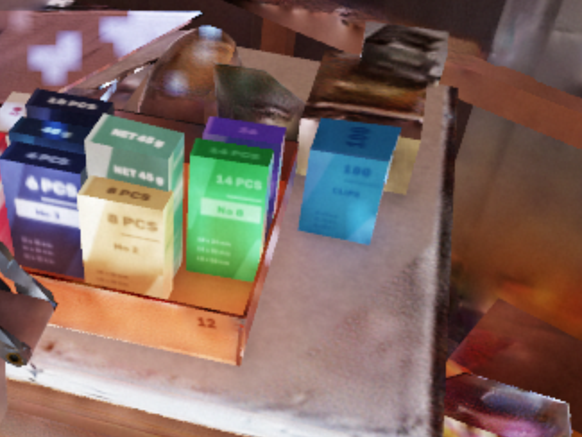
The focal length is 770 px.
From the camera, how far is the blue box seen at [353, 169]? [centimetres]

55.3 centimeters

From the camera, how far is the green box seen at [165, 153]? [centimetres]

45.6 centimeters

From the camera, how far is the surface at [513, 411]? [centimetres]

96.1 centimeters

